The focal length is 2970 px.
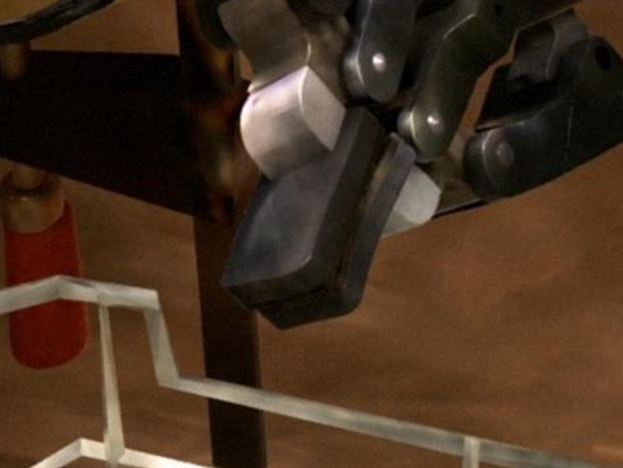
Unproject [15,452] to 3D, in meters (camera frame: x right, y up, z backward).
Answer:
(-0.186, -0.137, -1.865)

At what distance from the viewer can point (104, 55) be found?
0.909m

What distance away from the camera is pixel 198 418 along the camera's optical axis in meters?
1.888

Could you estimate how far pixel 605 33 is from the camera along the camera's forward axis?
2.232 m

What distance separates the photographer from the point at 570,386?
190.5cm

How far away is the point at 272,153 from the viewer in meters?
0.542

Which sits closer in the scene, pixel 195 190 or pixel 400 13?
pixel 400 13

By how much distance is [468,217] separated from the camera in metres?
2.052

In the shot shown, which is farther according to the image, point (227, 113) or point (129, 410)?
point (129, 410)

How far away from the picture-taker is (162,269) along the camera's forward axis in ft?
6.600

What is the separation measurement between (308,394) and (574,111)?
132.4 centimetres

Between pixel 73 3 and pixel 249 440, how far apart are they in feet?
1.067

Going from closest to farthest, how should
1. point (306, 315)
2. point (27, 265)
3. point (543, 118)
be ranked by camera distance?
point (306, 315) → point (543, 118) → point (27, 265)

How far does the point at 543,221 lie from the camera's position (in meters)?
2.046

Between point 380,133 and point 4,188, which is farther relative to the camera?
point 4,188

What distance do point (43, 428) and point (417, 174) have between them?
1.347 metres

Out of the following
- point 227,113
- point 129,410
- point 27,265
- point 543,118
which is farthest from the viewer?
point 129,410

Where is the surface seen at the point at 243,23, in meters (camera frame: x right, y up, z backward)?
(-0.012, 0.039, -0.544)

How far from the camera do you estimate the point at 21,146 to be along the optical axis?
91.7 cm

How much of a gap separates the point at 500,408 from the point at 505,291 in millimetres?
121

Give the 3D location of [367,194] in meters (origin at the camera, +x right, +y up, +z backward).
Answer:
(0.010, 0.007, -0.540)

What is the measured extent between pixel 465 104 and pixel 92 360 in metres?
1.388

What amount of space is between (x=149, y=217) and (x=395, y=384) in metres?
0.248
